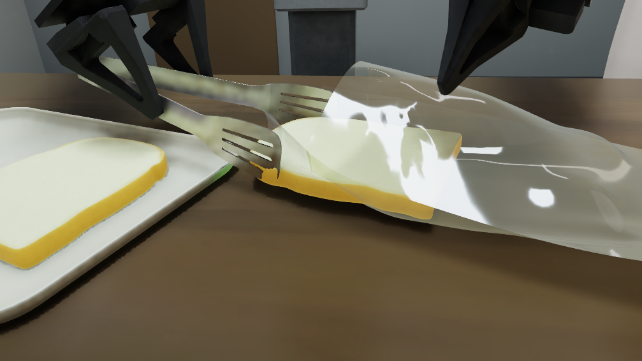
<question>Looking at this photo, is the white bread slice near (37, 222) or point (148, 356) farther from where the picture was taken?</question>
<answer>The white bread slice near (37, 222) is the farther one.</answer>
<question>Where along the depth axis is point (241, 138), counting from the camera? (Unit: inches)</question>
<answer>Depth: 12.1in.</answer>
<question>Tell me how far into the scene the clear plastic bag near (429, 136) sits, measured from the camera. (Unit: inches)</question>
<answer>Roughly 10.3in.</answer>
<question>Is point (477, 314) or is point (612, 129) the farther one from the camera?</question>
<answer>I think point (612, 129).</answer>
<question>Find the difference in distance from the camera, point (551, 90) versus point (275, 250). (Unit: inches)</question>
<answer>10.3in farther.</answer>
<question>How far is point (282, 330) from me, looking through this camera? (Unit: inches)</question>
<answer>That's 8.2in.</answer>
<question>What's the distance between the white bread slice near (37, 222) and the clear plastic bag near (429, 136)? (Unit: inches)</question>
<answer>It comes to 9.1in.</answer>
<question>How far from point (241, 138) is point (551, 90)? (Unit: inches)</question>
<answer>Straight line: 15.4in.</answer>
